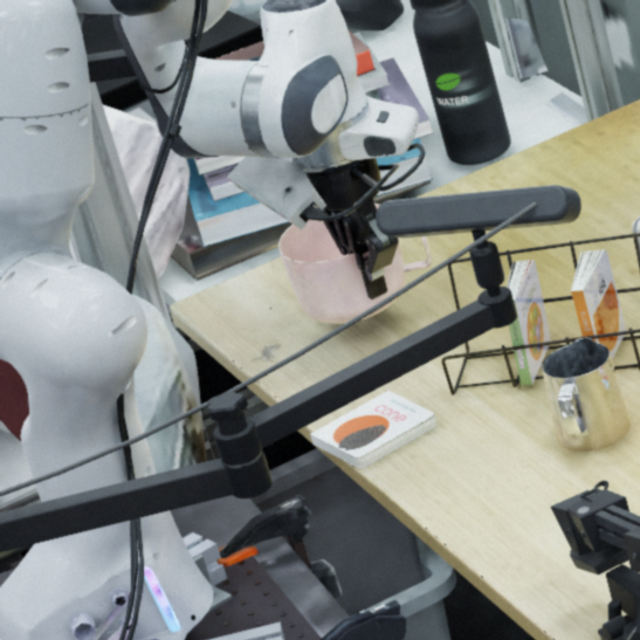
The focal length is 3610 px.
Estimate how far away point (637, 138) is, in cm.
412.9
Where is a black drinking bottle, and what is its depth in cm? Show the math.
Pixel: (474, 128)
Opposite edges: (428, 86), (492, 69)
Span in pixels = √((492 - 428)² + (86 - 69)²) = 66 px
True span ≈ 7.8 cm
Distance from the camera = focal length × true span / span in pixels = 3610 × 7.8 / 66 = 426.6 cm
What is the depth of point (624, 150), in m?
4.110
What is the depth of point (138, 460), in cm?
331.5
